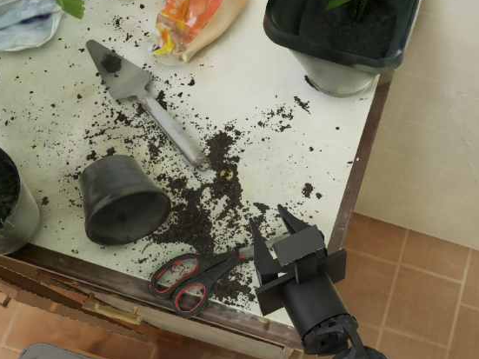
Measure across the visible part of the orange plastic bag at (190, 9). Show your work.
True size ≈ 11.0 cm
Endpoints: (162, 3), (233, 19)
Size in the image = √((233 - 162)² + (19 - 3)²) = 73 px
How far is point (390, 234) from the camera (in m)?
1.664
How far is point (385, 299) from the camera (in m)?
1.608
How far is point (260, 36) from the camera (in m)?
0.769
